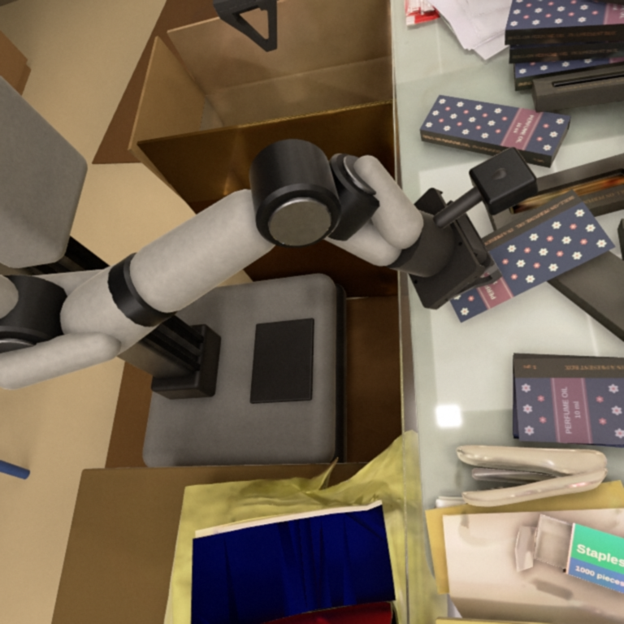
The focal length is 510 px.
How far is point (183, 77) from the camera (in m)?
1.156
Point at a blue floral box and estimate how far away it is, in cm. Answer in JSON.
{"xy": [557, 231], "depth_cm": 52.5}
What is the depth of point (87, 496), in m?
0.892
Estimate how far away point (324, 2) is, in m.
1.003
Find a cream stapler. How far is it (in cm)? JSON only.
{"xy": [588, 470], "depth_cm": 42.8}
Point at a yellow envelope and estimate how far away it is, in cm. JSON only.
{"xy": [600, 500], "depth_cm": 44.2}
